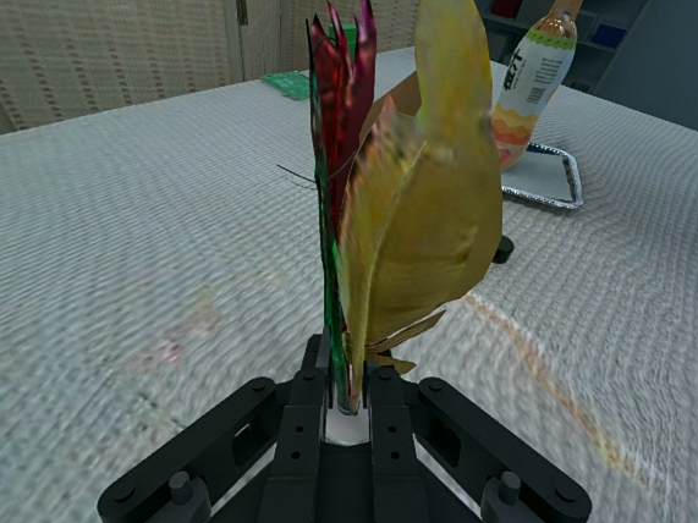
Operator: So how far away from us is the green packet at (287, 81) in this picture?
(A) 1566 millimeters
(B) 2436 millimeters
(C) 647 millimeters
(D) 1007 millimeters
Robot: C
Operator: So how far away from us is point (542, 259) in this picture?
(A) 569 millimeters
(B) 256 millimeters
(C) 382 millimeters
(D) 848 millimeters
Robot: C
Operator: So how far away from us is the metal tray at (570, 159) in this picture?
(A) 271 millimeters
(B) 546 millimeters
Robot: B
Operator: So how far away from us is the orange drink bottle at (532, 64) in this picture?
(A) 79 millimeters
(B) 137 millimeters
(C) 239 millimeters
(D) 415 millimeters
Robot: D
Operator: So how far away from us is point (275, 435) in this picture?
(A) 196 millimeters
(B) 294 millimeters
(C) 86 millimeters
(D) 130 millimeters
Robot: D
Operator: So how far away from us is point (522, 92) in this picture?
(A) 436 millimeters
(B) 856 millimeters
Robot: A
